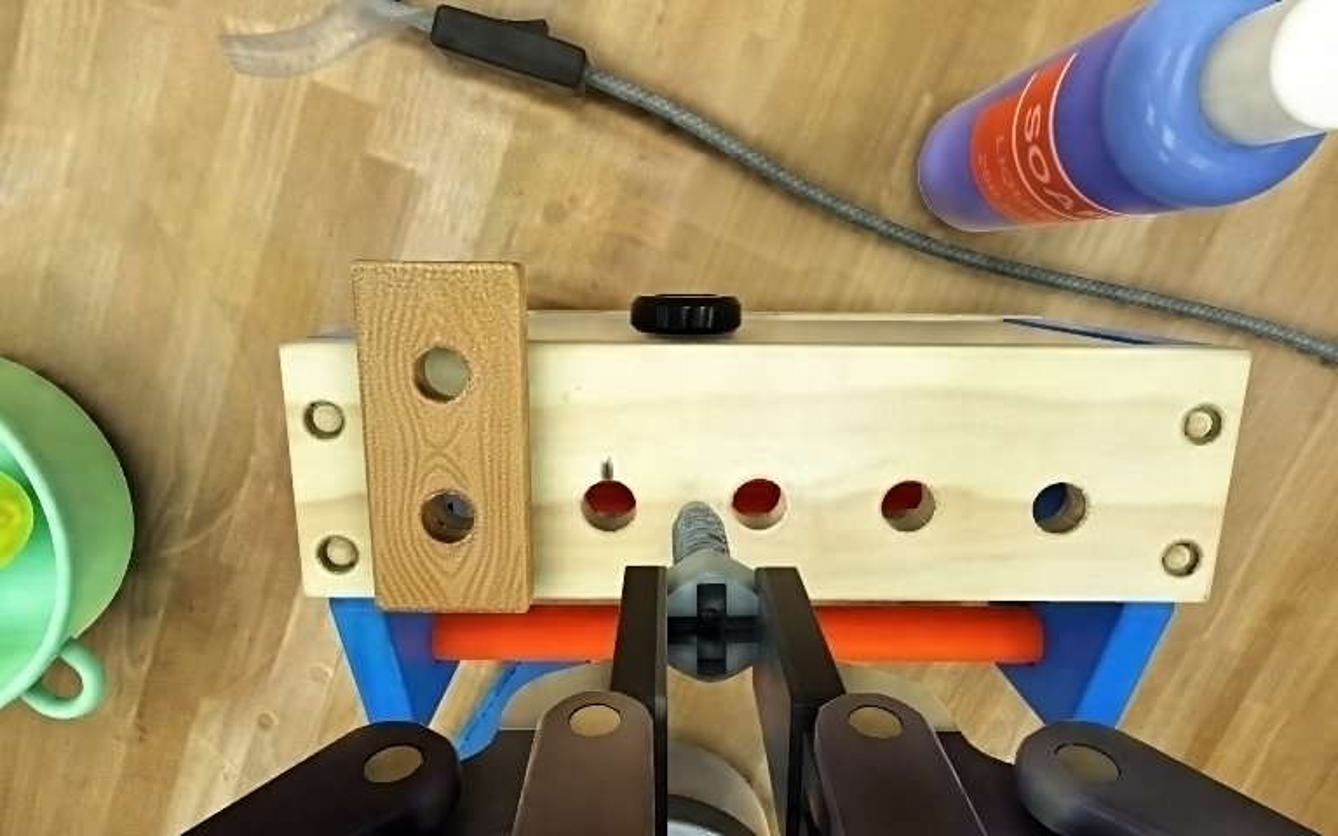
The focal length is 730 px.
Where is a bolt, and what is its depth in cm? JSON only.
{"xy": [702, 652], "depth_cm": 11.9}
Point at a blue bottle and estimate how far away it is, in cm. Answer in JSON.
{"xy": [1013, 147], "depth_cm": 21.1}
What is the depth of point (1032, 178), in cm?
20.8
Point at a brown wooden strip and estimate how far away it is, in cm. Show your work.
Location: (492, 577)
Edge pixels: (438, 261), (447, 613)
Apparent size = √((447 - 438)² + (613 - 261)²) = 352 px
Real size ≈ 8.9 cm
Distance from the camera = focal length × real size / apparent size = 730 × 8.9 / 352 = 18.5 cm
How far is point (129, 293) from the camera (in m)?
0.302
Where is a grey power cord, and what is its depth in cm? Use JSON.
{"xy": [565, 70], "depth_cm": 26.7}
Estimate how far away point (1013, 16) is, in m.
0.282
